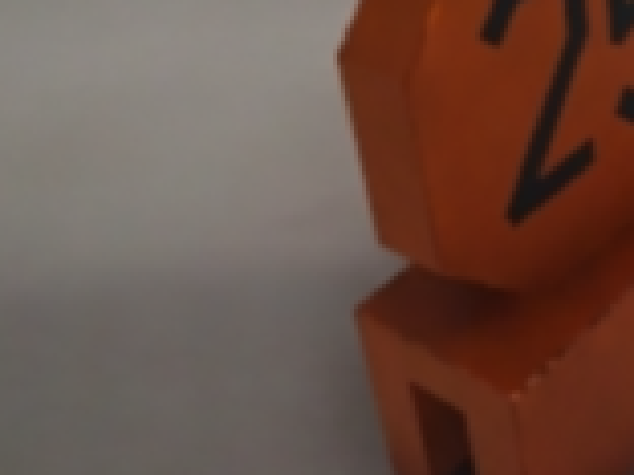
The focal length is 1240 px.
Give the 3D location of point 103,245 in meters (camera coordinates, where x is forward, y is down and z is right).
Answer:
(0.156, 0.001, -0.025)

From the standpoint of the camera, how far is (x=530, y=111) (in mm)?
91

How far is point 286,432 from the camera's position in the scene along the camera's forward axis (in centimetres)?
12.5

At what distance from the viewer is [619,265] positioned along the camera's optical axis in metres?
0.102

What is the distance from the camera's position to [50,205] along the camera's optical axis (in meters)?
0.166

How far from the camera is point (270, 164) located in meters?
0.163

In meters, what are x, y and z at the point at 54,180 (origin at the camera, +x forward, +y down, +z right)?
(0.170, -0.008, -0.033)

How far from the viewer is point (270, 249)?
14.9cm

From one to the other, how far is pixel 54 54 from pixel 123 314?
67 mm

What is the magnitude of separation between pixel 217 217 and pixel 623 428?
0.215ft

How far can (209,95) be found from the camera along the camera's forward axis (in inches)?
7.08

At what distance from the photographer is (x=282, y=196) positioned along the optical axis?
15.7 cm
